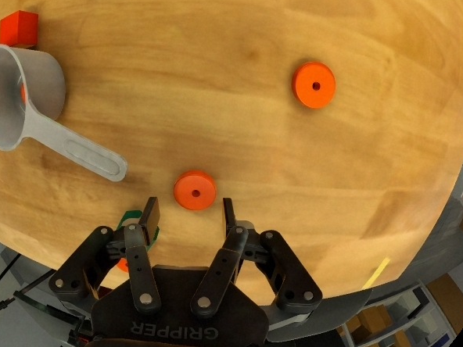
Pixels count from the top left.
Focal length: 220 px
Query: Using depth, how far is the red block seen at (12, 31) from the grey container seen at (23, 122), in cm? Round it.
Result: 9 cm
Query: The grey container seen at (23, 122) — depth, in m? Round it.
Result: 0.16 m
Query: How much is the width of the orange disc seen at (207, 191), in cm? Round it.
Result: 4 cm
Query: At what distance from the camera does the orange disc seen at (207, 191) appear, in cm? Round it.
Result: 18 cm
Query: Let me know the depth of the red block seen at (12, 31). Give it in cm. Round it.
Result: 12 cm
